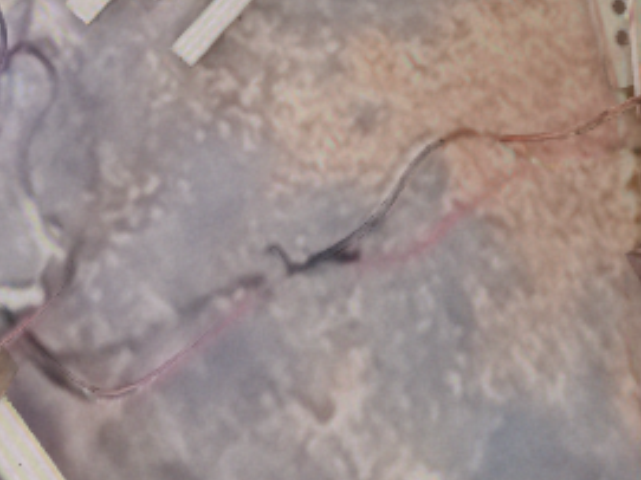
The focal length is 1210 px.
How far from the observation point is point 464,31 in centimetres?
105.4

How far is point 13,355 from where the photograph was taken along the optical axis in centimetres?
104.3

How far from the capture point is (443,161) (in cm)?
106.4

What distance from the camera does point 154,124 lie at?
1.03 meters

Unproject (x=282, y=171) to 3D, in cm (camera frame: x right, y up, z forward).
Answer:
(-3.3, 6.0, 105.2)

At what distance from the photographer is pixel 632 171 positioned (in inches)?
42.25

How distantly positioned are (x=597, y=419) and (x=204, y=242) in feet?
1.27

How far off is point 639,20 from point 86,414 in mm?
581

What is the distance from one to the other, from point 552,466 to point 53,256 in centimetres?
48.4

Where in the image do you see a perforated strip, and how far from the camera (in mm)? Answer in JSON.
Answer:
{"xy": [609, 20], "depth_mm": 1047}

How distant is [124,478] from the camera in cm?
106.8

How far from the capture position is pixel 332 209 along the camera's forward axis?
1.06 meters

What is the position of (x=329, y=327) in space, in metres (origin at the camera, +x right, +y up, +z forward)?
(0.008, -0.076, 1.074)

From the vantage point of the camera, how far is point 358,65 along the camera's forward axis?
1.05 meters
